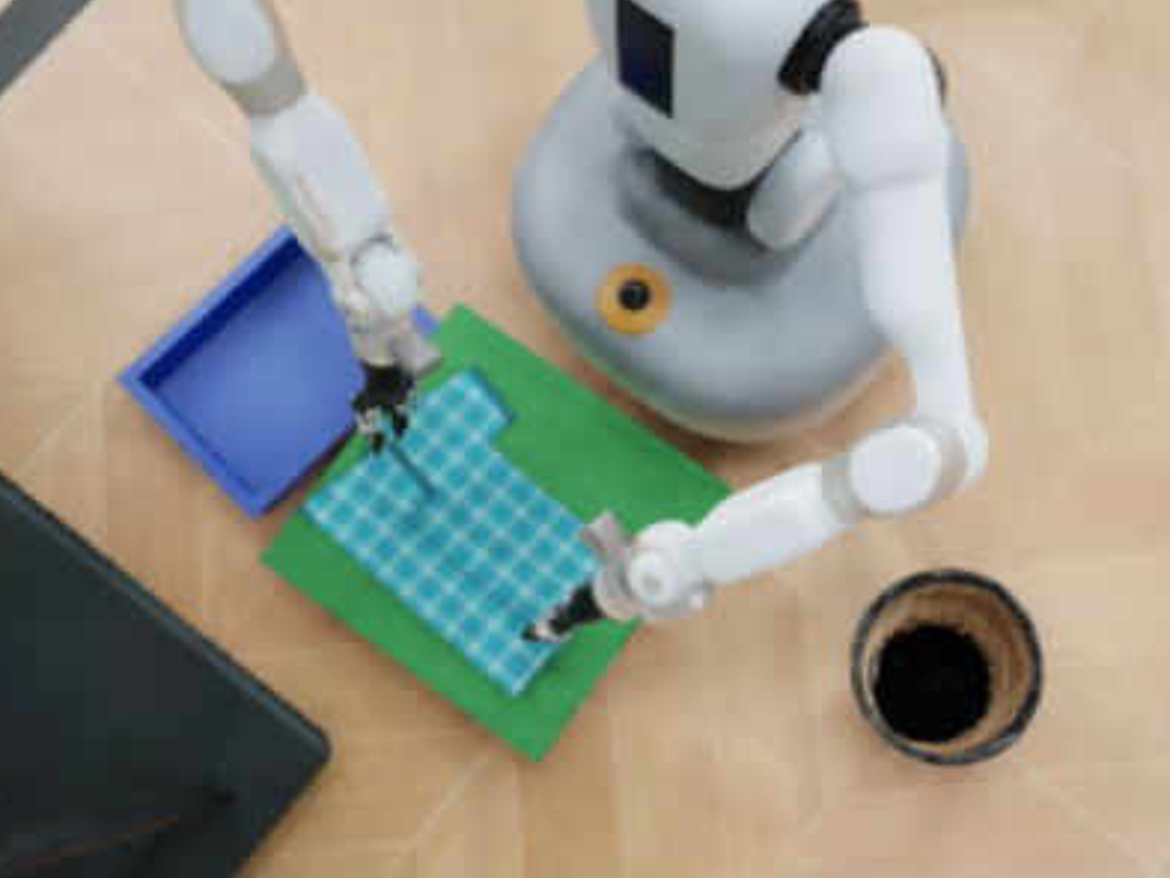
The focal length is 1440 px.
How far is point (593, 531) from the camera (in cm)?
165.1
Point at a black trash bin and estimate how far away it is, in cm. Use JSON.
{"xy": [921, 668], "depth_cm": 198.9}
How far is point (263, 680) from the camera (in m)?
2.035
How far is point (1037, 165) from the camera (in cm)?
214.8
